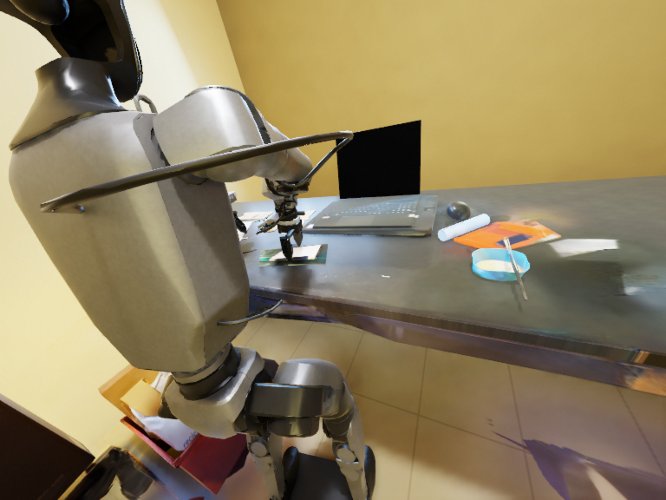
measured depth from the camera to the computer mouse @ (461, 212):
69.3 cm
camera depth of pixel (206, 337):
27.6 cm
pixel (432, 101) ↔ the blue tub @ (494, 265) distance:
119.7 cm
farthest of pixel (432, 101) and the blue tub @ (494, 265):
Pixel (432, 101)
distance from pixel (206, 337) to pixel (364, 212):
65.1 cm
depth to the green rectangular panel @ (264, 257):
72.8 cm
